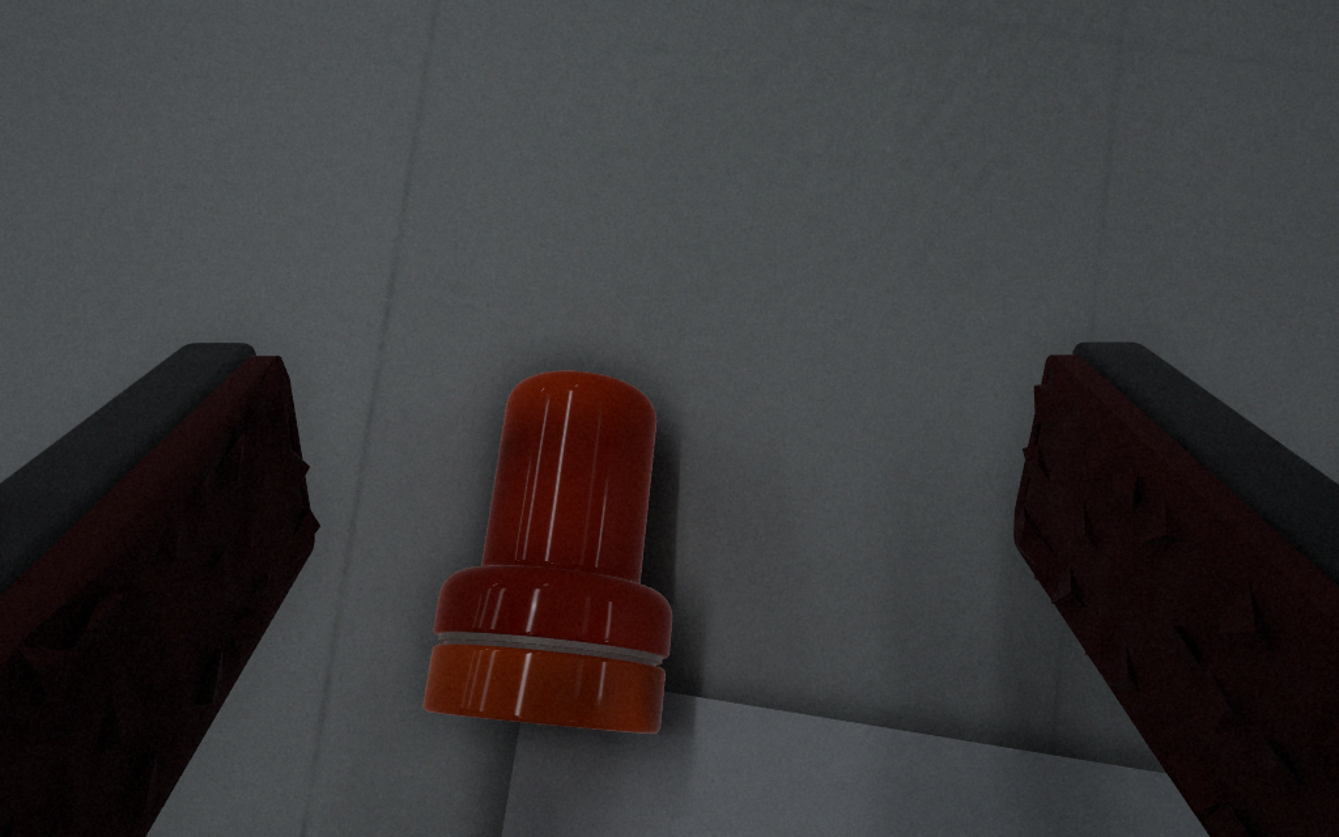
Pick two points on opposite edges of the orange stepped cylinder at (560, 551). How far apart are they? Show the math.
Real span ≈ 3.0 cm
Opposite edges: (550, 651), (579, 371)
Span in the image = √((579 − 550)² + (651 − 371)²) = 281 px
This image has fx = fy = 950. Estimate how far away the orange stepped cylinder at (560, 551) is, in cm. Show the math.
Depth = focal length × real span / span in the image = 950 × 3.0 / 281 = 10.1 cm
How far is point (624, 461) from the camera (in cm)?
10.3
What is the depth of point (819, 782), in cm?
11.3
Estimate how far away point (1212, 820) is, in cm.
4.9
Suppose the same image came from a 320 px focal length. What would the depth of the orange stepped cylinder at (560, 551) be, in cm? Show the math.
Depth = focal length × real span / span in the image = 320 × 3.0 / 281 = 3.4 cm
